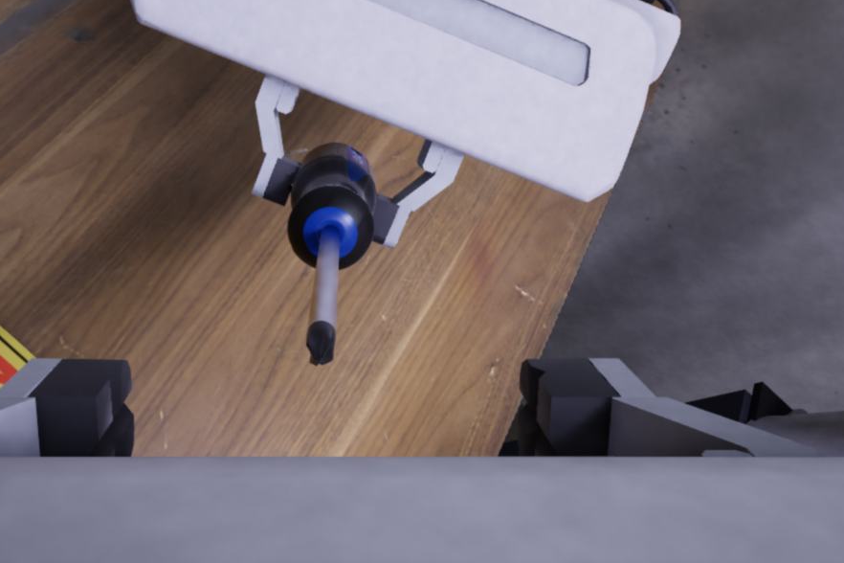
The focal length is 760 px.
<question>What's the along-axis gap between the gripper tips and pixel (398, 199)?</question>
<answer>Pixel (398, 199) is 18.8 centimeters ahead.</answer>
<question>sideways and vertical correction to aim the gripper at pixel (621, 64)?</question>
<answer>Shift it 10.9 centimeters right and 5.3 centimeters up.</answer>
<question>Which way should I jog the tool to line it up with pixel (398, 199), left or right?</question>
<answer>Right, no doubt.</answer>
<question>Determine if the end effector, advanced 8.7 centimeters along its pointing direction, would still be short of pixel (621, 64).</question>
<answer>Yes.</answer>
